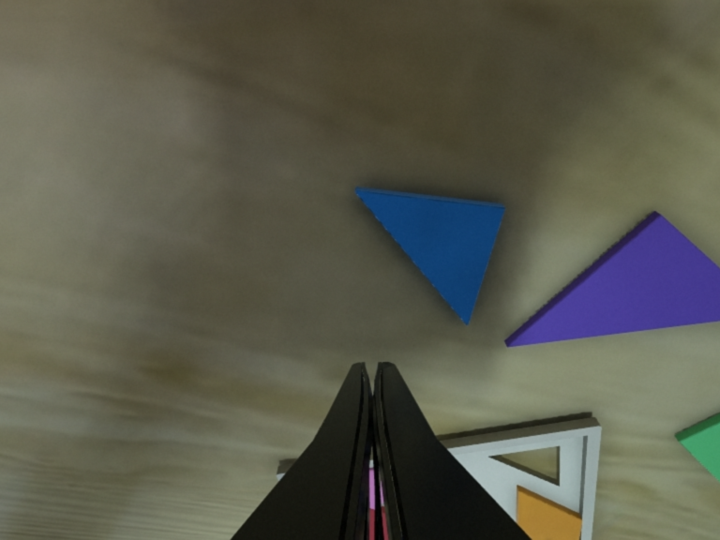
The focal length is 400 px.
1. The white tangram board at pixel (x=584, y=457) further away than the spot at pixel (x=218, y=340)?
Yes
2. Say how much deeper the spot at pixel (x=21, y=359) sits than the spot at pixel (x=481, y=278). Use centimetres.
About 2.5 centimetres
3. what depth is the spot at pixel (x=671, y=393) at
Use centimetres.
About 14.4 centimetres
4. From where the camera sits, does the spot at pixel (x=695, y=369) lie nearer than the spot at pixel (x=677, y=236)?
No
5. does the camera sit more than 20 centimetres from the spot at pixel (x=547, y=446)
No
